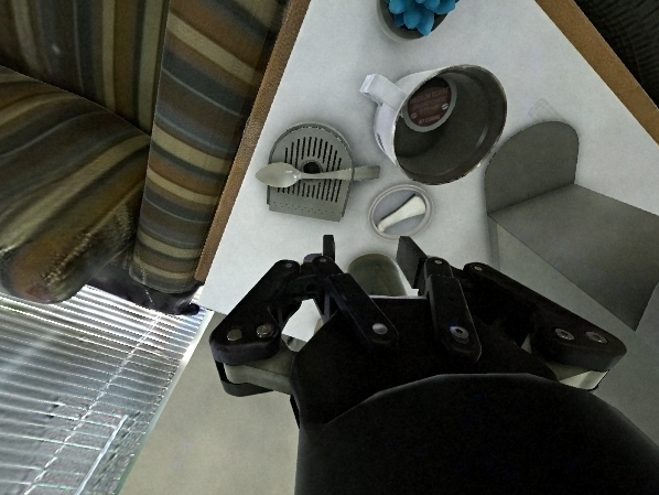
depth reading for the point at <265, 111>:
0.285 meters.
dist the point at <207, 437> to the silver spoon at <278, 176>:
0.745 meters.
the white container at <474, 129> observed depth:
0.211 meters.
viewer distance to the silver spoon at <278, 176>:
0.272 meters.
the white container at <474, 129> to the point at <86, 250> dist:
0.545 meters.
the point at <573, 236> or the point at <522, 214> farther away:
The point at <522, 214>.
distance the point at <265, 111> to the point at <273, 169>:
0.088 meters.
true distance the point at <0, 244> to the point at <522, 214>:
0.690 meters.
